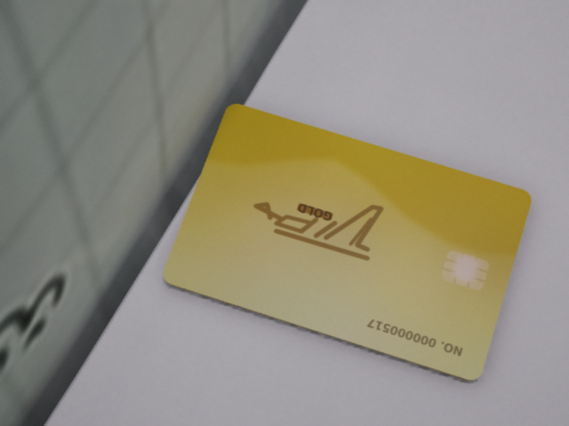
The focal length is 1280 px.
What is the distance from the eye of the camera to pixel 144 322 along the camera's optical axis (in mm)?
332

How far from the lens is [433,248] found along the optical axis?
335mm

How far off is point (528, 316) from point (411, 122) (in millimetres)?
62

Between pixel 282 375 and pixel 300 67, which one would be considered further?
pixel 300 67

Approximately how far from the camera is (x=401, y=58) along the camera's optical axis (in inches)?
14.09

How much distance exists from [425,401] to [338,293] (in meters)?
0.035

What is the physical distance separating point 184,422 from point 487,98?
121 millimetres

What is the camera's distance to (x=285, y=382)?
32.6 centimetres

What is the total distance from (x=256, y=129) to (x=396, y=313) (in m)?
0.064

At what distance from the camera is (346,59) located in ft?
1.174

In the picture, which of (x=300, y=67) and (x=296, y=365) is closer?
(x=296, y=365)

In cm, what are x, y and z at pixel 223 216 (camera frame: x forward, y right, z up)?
(33.9, -1.6, -0.1)

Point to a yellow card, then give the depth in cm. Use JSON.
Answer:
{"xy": [320, 270], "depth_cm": 33.4}

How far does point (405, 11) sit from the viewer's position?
363 mm

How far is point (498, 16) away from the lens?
0.362 metres

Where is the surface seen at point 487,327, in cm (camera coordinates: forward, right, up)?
(32.8, 5.2, -2.9)

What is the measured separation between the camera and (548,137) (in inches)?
13.73
